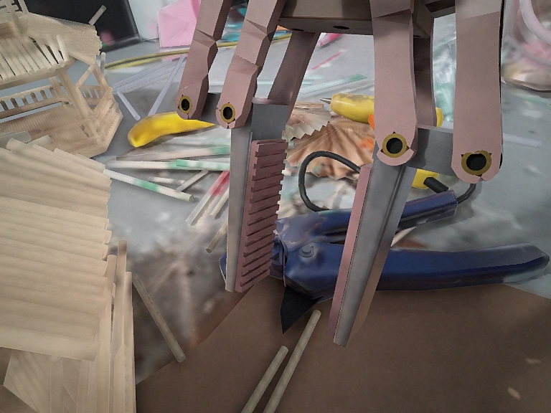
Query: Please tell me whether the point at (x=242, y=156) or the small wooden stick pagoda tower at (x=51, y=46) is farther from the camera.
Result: The small wooden stick pagoda tower at (x=51, y=46)
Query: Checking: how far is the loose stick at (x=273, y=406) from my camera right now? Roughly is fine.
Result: 18 centimeters
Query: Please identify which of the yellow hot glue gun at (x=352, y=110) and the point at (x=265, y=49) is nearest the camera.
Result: The point at (x=265, y=49)
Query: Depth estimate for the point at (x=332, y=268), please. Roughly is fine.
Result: 23 centimeters
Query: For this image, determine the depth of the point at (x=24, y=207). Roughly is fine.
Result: 14 centimeters
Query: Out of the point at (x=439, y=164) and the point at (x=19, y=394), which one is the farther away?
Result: The point at (x=19, y=394)
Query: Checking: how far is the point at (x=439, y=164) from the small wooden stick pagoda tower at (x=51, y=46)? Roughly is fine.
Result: 38 centimeters
